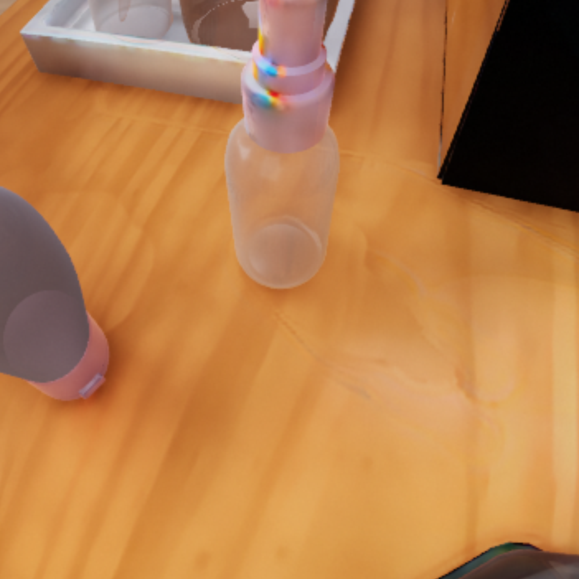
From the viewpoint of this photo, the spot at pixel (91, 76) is 22.3 centimetres away.
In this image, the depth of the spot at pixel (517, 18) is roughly 12.5 centimetres.
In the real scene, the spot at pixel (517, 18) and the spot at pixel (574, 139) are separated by 5.9 centimetres, point to point.
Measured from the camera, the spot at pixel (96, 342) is 15.3 centimetres away.
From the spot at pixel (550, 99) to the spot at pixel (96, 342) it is 17.0 centimetres.
